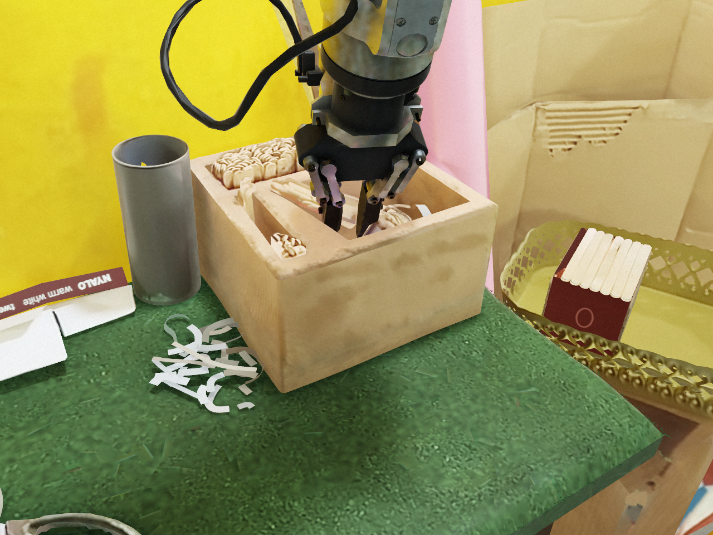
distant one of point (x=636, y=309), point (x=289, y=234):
point (x=636, y=309)
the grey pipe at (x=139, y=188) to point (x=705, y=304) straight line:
59 cm
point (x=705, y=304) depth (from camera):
76 cm
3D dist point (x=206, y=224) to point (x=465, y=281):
22 cm
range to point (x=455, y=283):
58 cm
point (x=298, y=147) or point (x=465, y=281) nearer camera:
point (x=298, y=147)
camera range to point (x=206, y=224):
59 cm
